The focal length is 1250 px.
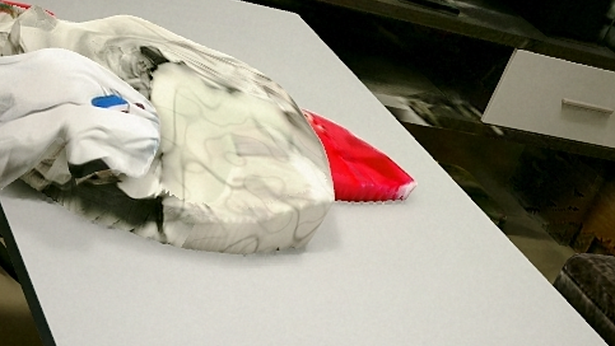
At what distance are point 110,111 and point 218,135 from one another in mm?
147

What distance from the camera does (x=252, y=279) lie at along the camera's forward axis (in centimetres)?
135.5

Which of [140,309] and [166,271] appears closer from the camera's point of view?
[140,309]

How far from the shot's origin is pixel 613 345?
8.052 ft

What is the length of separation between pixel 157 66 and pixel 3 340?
115.7 centimetres

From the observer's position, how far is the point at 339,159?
163.0cm

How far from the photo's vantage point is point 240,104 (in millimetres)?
1450

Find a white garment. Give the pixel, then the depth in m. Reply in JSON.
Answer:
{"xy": [61, 101], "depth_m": 1.279}

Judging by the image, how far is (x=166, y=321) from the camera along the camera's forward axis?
3.984 feet

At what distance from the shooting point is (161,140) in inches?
53.23

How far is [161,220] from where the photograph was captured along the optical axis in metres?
1.331

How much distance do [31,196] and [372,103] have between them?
81.3cm

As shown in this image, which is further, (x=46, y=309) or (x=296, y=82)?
(x=296, y=82)

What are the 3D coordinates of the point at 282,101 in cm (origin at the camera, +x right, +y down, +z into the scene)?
(-3.1, -8.8, 151.9)

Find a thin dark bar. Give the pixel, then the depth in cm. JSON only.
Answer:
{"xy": [452, 12], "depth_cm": 317.4}

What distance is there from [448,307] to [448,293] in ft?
0.120

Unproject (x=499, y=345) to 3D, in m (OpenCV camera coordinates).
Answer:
(0.222, 0.199, 1.437)

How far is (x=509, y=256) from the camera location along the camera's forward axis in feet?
5.514

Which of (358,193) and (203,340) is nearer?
(203,340)
